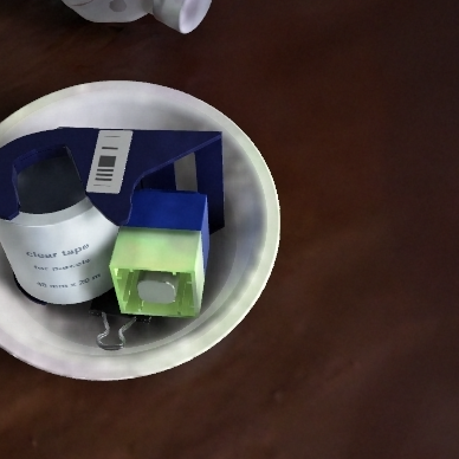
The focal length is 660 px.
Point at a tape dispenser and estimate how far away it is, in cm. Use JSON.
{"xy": [46, 211], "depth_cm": 28.5}
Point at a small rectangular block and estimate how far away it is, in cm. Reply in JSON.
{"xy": [168, 215], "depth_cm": 25.5}
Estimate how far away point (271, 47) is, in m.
0.353
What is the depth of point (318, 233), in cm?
30.7
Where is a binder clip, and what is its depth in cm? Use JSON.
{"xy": [99, 309], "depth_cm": 26.9}
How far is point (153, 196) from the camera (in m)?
0.262
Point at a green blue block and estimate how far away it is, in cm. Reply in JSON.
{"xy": [172, 271], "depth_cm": 24.0}
